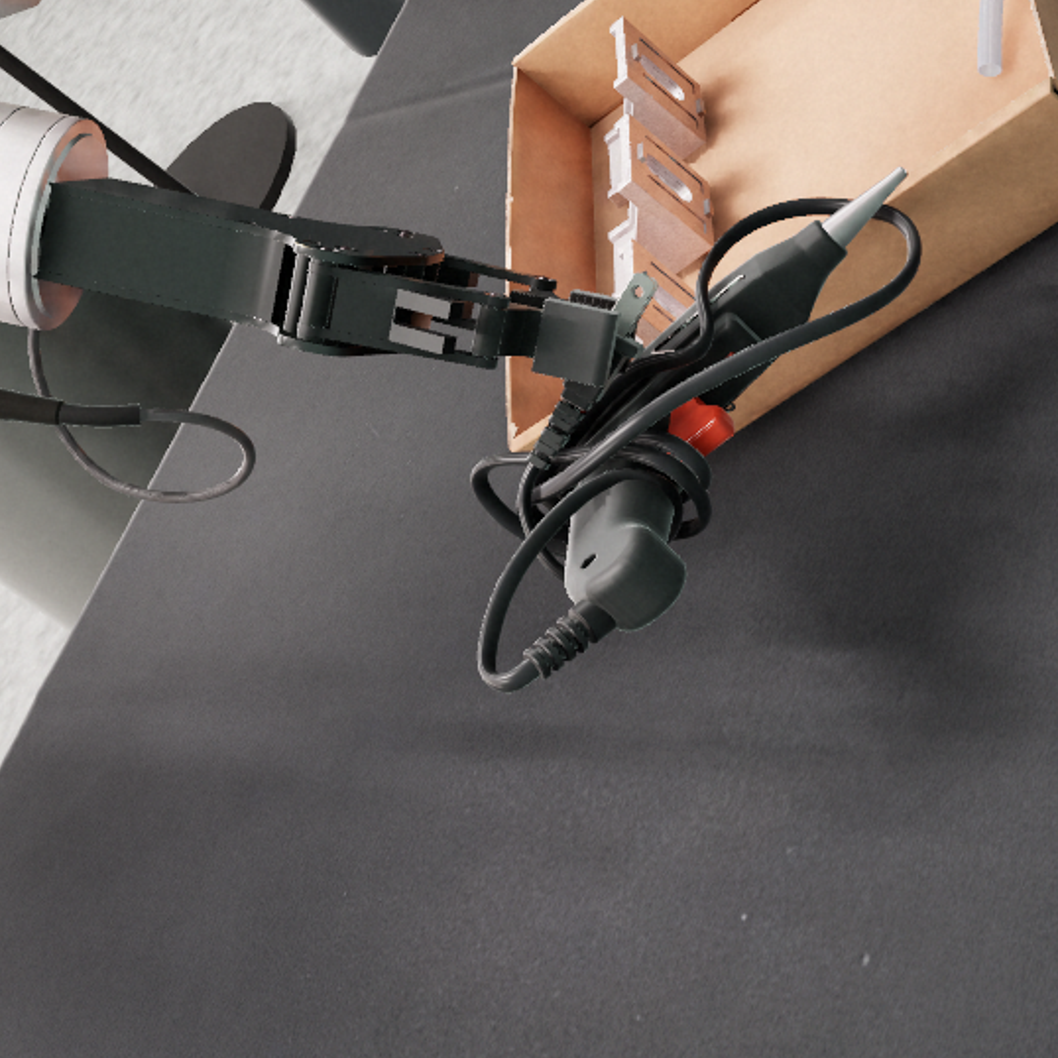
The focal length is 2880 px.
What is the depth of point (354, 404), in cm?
103.8
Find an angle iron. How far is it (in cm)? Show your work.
Location: (647, 75)
Edges: (617, 60), (705, 139)
Span in pixels = √((705 - 617)² + (139 - 60)²) = 118 px
Actual span ≈ 4.1 cm
Distance from the camera = focal length · actual span / span in pixels = 2880 · 4.1 / 118 = 100.1 cm
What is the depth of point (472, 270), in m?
0.765
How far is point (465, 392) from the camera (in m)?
0.986
